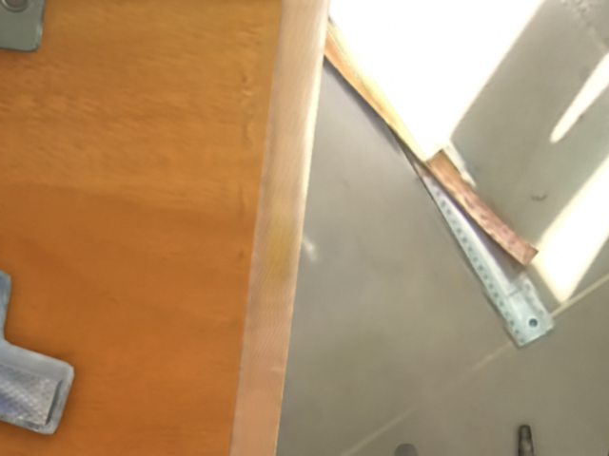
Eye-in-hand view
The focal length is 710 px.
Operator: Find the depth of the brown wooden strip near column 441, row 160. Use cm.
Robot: The camera is 65.0 cm from the brown wooden strip near column 441, row 160.
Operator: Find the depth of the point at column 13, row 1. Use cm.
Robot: The camera is 18.4 cm from the point at column 13, row 1.
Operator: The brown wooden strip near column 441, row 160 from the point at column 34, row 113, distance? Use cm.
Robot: About 50.4 cm.
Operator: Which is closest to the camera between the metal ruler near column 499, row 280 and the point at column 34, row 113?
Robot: The nearer one is the point at column 34, row 113.
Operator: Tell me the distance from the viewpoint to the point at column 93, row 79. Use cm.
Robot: The depth is 18.6 cm.
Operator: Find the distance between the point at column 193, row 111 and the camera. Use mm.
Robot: Its depth is about 185 mm.
